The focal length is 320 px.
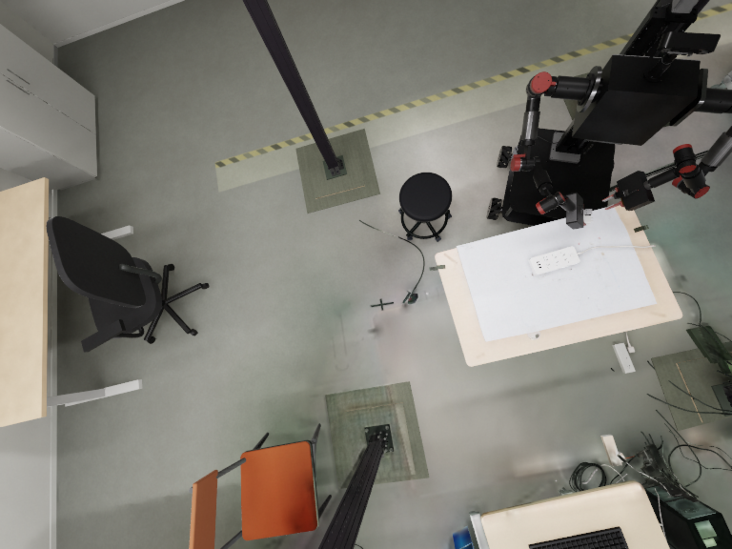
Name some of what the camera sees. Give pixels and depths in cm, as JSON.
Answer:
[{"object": "white power strip", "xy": [564, 254], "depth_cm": 156.5}, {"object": "stool", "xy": [435, 197], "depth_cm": 195.7}]

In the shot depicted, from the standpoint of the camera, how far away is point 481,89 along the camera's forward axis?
2.551m

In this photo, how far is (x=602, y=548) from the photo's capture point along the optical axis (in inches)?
49.30

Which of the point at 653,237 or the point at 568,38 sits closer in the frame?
the point at 653,237

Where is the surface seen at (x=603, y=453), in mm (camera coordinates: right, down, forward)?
(1432, 1076, 1938)

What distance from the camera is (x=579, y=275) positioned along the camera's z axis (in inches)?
61.51

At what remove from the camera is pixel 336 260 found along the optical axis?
2.450m

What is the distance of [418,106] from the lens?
8.554 ft

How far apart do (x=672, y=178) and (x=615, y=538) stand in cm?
142.1

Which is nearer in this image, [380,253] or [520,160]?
[520,160]

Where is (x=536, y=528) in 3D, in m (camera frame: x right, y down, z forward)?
(0.695, 1.038, 1.315)

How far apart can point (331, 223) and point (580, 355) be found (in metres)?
1.942

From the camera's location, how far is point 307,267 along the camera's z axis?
247.6cm

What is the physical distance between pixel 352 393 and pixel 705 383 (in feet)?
7.046

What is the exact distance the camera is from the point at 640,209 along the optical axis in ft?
7.168

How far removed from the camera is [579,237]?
1598 mm

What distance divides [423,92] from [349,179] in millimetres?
949

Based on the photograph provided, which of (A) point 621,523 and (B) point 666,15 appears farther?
(A) point 621,523
